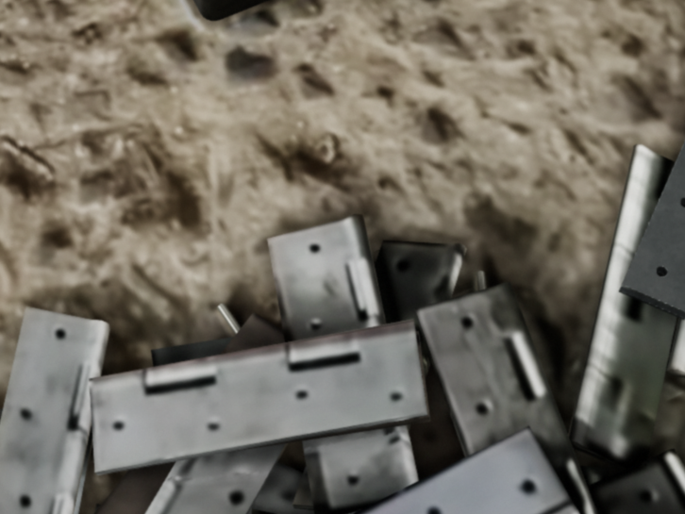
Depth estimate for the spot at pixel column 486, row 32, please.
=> 805 mm
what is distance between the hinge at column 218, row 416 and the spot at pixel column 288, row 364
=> 32 mm
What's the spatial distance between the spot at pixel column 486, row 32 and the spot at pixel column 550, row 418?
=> 185 mm
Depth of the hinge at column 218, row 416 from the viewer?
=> 696 mm
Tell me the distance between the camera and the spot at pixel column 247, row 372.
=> 702 mm
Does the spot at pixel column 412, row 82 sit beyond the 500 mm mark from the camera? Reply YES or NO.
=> YES
